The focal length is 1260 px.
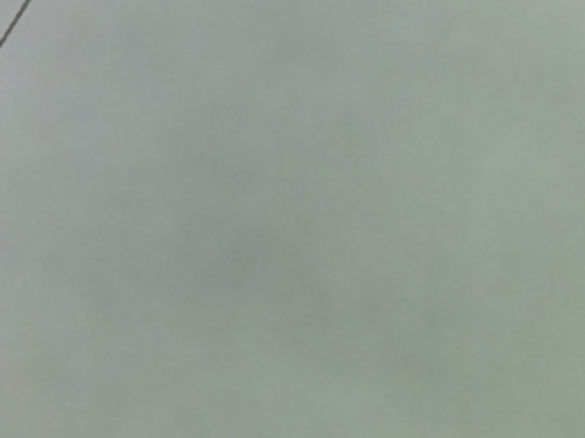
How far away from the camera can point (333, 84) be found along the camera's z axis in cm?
24.9

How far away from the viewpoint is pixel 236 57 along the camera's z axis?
25.3cm

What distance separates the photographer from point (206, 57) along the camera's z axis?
254 mm

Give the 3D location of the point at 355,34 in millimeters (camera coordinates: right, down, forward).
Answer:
(13, -36, 249)

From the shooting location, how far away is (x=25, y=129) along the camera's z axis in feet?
0.853

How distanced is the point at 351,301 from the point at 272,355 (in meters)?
0.019

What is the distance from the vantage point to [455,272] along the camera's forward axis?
243 mm

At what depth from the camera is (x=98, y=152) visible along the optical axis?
257 millimetres

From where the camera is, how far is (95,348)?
0.838 ft

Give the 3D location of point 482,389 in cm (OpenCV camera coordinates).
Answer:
(3.7, 3.3, 24.1)

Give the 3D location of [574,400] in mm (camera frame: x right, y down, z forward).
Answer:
(54, 35, 238)

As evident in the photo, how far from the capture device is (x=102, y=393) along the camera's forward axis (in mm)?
255

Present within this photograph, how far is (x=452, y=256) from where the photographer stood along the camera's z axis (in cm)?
24.3
